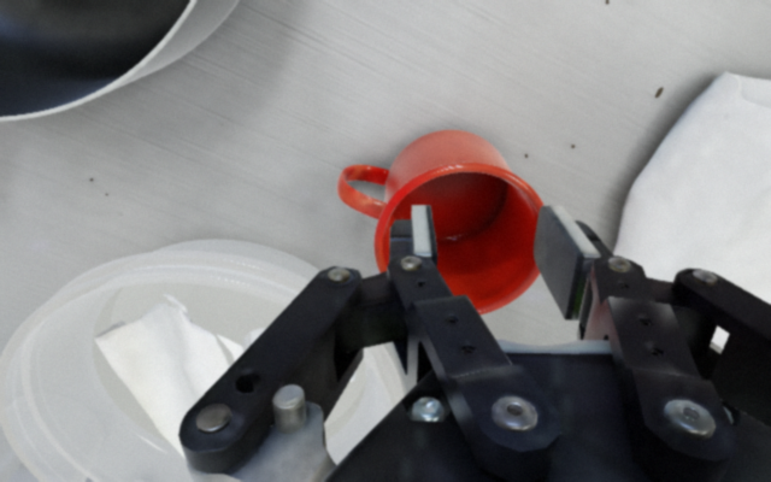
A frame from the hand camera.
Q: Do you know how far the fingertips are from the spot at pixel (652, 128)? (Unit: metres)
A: about 0.195 m
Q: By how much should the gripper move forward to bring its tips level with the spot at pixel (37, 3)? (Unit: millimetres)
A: about 142 mm
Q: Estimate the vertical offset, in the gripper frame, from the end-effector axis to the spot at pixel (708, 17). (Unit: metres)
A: up by 0.058 m
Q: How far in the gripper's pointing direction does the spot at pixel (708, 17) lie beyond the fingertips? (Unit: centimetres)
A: about 14.6 cm
